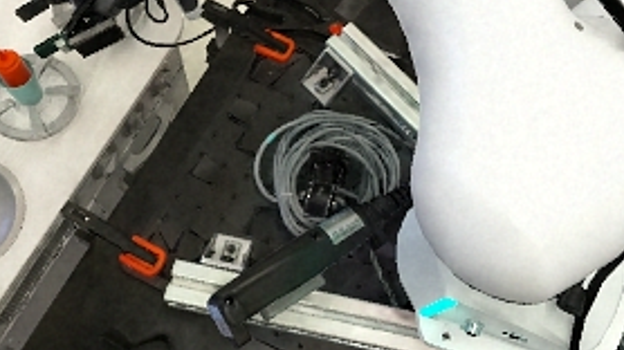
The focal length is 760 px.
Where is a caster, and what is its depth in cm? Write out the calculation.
Location: (328, 167)
Opposite edges: (314, 217), (331, 150)
Apparent size = √((331 - 314)² + (217 - 150)²) = 69 px
True size ≈ 6.8 cm
Distance = focal length · true size / apparent size = 760 · 6.8 / 69 = 74.9 cm
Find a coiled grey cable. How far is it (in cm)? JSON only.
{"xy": [360, 124], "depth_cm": 79.3}
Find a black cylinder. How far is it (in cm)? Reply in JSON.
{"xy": [297, 268], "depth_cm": 67.2}
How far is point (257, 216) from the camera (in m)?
0.767
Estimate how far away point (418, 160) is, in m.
0.365
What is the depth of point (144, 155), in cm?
116.6
